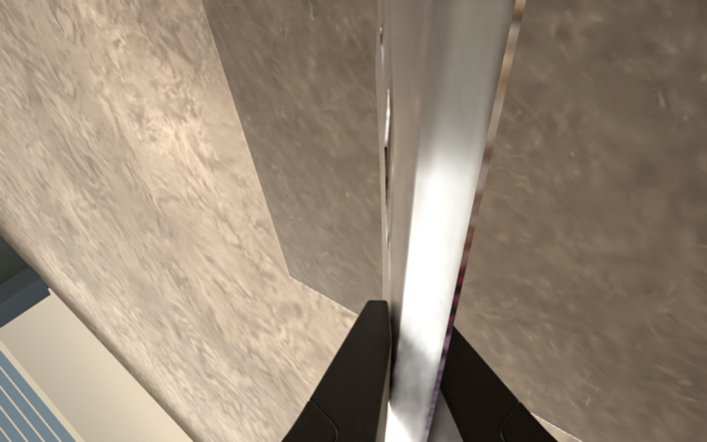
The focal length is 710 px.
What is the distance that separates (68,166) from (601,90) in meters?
1.01

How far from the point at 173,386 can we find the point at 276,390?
0.63 m

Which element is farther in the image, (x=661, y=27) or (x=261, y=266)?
(x=261, y=266)

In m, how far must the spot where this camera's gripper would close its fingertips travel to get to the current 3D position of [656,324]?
0.25

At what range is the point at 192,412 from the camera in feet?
5.17

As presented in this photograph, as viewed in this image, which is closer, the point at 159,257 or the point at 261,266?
the point at 261,266

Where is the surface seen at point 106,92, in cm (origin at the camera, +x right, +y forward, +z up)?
(-28.2, 81.2, 14.7)

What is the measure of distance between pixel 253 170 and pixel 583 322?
360 millimetres

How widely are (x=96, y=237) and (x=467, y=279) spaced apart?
0.99 meters

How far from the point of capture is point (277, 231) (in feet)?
1.97

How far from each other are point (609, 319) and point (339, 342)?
1.338 ft

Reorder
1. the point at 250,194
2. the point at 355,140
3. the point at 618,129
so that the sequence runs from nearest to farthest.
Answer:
the point at 618,129 → the point at 355,140 → the point at 250,194

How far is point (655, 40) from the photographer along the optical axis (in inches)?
10.27

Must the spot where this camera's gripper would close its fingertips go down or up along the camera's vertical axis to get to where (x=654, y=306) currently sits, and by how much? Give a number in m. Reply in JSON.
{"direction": "down", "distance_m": 0.023}

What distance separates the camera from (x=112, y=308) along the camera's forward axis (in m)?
1.55

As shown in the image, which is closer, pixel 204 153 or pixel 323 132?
pixel 323 132

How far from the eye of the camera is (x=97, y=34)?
736mm

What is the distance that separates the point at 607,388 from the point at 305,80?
0.832ft

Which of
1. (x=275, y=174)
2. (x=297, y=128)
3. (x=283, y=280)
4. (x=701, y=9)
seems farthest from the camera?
(x=283, y=280)

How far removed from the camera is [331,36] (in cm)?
39.7

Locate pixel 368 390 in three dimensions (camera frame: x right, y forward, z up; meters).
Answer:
(0.002, 0.107, -0.026)

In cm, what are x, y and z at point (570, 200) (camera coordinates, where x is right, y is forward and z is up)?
(10.3, 33.7, 1.0)

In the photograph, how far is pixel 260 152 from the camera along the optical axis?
1.772 ft

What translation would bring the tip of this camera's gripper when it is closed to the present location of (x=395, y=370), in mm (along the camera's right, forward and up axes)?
(-3, -21, -7)

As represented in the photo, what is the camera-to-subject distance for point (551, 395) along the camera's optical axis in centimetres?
44.3

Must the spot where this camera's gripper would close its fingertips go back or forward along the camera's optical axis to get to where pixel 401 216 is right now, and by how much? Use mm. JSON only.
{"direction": "back", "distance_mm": 34}

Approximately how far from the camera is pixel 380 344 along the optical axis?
4.73 inches
